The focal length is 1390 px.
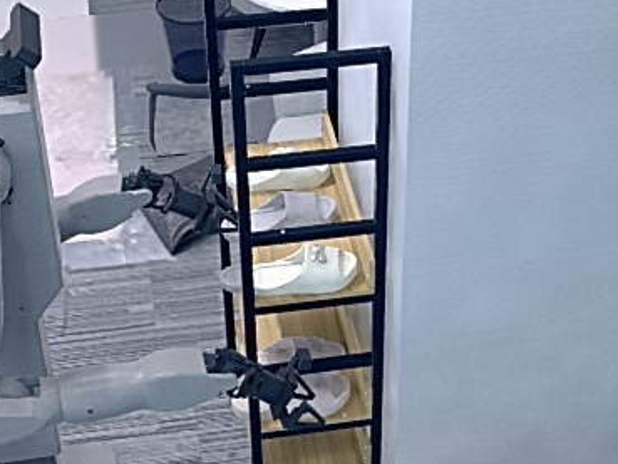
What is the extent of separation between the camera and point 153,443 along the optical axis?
377.3 cm

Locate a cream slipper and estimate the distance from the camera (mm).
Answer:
(337, 263), 2919 mm

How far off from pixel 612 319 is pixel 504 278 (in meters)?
0.29

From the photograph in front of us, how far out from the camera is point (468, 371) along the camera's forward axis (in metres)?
2.95

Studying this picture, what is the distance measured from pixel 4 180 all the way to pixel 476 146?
866mm

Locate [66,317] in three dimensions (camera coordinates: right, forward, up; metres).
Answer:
(-0.730, 4.186, -0.257)

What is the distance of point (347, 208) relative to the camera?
3108mm

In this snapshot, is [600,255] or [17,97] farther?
[600,255]

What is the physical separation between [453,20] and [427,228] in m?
0.46

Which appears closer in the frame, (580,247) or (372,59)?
(372,59)

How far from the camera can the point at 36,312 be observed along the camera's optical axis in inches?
107.42

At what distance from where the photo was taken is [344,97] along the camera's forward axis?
324.0cm

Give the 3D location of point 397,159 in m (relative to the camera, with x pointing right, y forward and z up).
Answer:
(0.171, 2.670, 0.139)

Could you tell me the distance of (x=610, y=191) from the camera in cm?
271.6

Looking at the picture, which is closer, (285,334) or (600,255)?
(600,255)

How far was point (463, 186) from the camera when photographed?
2.65 meters

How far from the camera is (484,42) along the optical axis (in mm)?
2460
